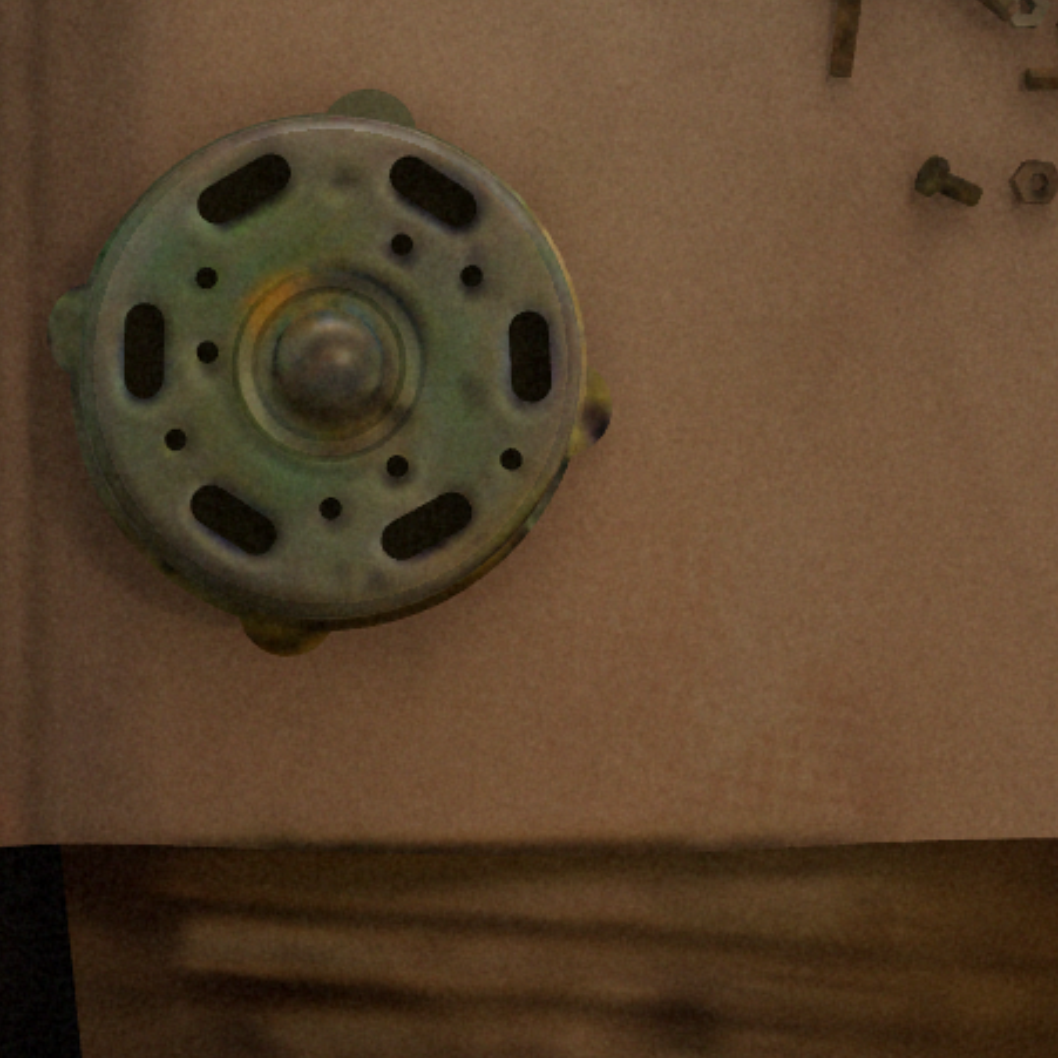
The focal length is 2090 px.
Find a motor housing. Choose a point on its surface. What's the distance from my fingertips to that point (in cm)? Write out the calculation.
Where the fingertips would meet: at (240, 1021), depth ≈ 9.1 cm
Motor housing: at (240, 378), depth ≈ 30.9 cm
Ahead = object depth - fingertip depth = 30.9 - 9.1 = 21.8 cm
Right of the fingertips ≈ -0.2 cm
Down from the fingertips ≈ -1.6 cm
Straight-line distance = sqrt(ahead^2 + right^2 + down^2) = sqrt(21.8^2 + (-0.2)^2 + (-1.6)^2) = 21.9 cm
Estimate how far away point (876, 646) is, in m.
0.336
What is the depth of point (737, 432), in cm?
33.9
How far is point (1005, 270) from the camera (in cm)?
34.0
